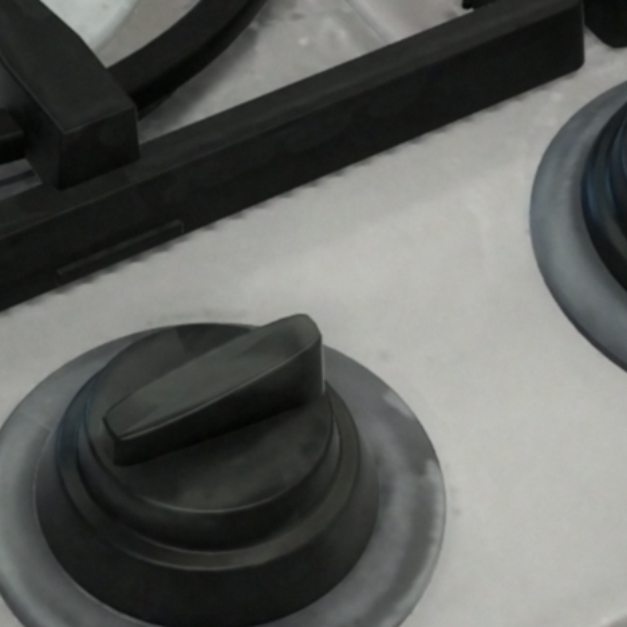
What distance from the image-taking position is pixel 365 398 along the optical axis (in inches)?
11.96

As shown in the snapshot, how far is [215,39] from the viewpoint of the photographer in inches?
12.90

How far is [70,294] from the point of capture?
0.315 meters

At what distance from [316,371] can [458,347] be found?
0.034m

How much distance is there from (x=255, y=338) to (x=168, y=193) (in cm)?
3.9

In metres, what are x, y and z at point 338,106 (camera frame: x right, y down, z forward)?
(0.003, -0.025, 0.323)

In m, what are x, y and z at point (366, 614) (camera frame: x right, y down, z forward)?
(0.006, 0.031, 0.284)

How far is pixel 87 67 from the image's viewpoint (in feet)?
1.022

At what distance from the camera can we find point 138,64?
0.322 meters

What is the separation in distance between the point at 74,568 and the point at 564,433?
0.059 meters

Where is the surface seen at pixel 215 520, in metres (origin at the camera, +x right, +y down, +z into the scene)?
(-0.010, 0.021, 0.276)

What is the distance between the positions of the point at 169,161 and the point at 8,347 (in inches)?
1.13

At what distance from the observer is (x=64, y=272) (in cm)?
31.3

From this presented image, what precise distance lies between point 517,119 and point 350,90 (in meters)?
0.026

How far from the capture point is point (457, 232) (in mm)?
325

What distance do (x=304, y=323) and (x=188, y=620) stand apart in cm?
3.3

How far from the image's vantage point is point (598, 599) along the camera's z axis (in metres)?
0.290

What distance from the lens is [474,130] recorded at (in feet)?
1.106
